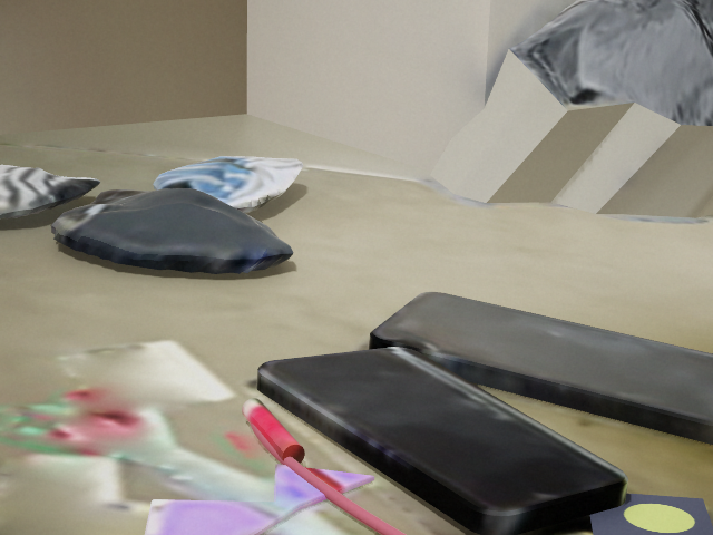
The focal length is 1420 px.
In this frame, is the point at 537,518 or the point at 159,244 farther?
the point at 159,244

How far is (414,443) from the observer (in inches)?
20.68

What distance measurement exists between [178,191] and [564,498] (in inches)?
13.69

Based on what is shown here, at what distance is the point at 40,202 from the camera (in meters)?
0.79

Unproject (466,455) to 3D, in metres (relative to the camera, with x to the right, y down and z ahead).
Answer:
(0.040, 0.068, 0.518)

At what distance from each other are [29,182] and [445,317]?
10.62 inches

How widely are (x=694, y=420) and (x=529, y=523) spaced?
12.4 centimetres

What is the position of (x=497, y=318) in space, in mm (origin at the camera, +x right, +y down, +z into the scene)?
(67, 24, 675)

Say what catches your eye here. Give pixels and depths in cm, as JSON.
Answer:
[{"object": "black-white striped cloth", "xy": [31, 186], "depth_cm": 79.6}, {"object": "dark grey phone", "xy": [643, 380], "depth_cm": 61.1}, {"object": "black phone", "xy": [429, 405], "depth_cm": 56.3}]

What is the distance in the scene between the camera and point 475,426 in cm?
54.5

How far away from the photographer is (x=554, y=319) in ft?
2.23

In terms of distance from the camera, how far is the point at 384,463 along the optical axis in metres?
0.52

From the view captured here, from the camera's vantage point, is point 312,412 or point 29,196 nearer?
point 312,412

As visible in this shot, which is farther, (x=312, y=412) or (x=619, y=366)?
(x=619, y=366)

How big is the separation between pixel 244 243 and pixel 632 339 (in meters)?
0.20

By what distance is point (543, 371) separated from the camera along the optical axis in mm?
612

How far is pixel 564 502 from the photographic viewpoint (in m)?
0.49

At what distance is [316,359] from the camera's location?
604 millimetres
